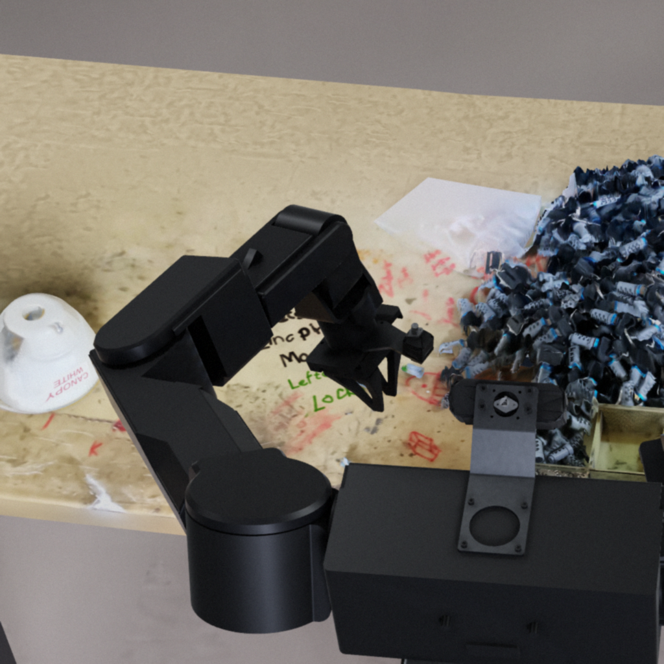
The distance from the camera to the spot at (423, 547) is 1.76 m.
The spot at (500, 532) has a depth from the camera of 1.77 m.
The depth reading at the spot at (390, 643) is 1.82 m.
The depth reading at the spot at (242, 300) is 2.20 m.
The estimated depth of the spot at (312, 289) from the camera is 2.28 m.
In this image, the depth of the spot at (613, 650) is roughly 1.77 m.
